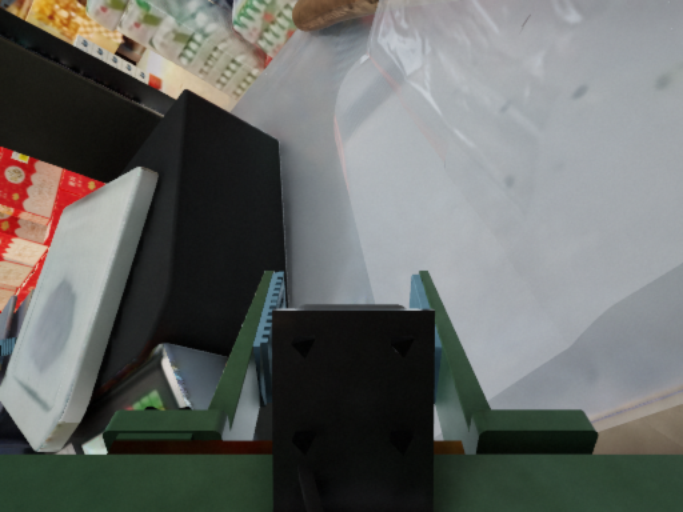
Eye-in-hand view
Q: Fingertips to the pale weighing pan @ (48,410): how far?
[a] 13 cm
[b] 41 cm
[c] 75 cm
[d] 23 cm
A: [b]
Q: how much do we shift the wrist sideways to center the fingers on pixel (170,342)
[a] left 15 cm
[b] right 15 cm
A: [a]
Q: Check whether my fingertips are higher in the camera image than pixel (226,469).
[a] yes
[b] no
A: [a]
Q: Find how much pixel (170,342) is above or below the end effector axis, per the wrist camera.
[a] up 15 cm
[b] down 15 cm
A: [b]
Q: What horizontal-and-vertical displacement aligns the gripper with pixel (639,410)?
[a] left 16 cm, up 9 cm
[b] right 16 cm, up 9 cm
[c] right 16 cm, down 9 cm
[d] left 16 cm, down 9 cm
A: [c]
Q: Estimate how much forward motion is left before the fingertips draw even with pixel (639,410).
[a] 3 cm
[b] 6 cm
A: [a]
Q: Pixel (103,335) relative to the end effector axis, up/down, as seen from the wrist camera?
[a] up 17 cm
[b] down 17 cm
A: [b]
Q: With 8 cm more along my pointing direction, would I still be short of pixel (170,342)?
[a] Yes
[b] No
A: [a]
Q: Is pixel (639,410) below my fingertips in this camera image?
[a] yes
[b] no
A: [a]
